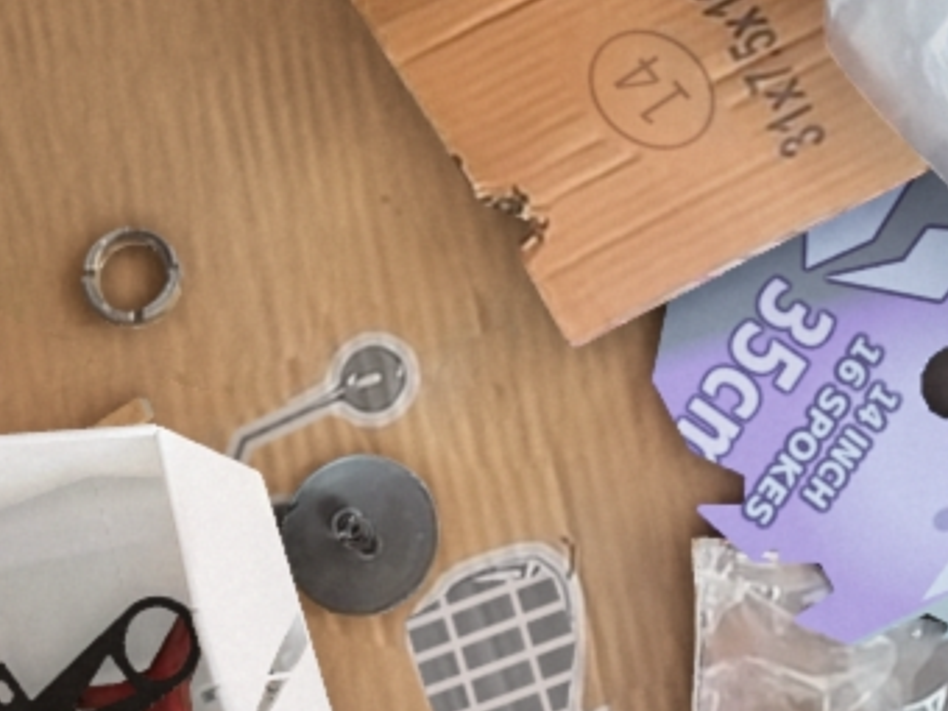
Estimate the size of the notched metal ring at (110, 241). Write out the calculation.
Real size ≈ 3.8 cm
Opposite edges: (97, 312), (167, 242)
Apparent size = sqrt((167 - 97)^2 + (312 - 242)^2) = 99 px
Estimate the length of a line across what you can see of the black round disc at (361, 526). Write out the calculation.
Real size ≈ 6.1 cm
Opposite edges: (361, 454), (361, 618)
Apparent size = 618 - 454 = 164 px
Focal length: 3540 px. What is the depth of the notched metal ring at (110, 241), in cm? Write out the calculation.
Depth = focal length * real size / apparent size = 3540 * 3.8 / 99 = 135.9 cm
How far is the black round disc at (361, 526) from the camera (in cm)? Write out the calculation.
Depth = focal length * real size / apparent size = 3540 * 6.1 / 164 = 131.7 cm
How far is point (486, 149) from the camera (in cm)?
131.8
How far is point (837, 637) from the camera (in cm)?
127.8
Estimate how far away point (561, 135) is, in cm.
131.7
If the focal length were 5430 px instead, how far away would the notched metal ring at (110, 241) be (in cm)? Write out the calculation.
Depth = focal length * real size / apparent size = 5430 * 3.8 / 99 = 208.4 cm
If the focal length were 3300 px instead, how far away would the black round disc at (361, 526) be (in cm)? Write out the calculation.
Depth = focal length * real size / apparent size = 3300 * 6.1 / 164 = 122.7 cm
